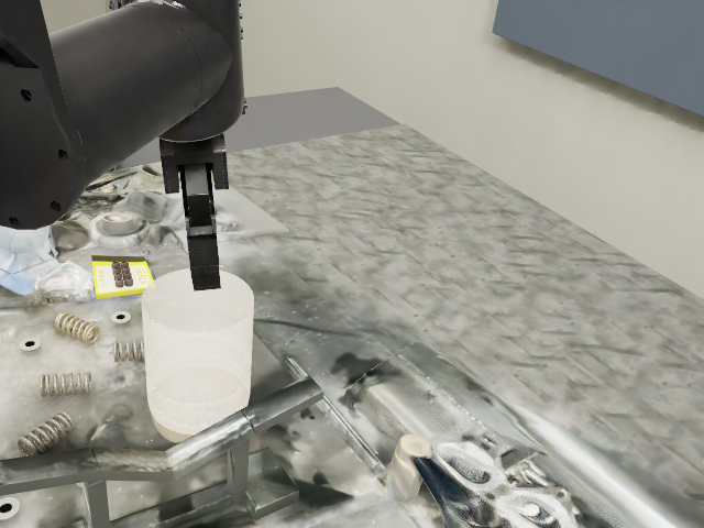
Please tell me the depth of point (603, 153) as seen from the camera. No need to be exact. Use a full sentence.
The distance from the camera to point (603, 153) is 153 centimeters.
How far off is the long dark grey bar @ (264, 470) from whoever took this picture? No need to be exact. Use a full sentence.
Relative to the camera, the long dark grey bar @ (264, 470) sits at a depth of 72 centimeters.
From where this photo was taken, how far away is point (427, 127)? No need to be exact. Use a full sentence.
Point (427, 127) lies at roughly 199 centimeters from the camera.
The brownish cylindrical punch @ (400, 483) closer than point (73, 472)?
no
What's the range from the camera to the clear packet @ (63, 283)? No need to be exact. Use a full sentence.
The camera depth at the clear packet @ (63, 283) is 95 centimeters.
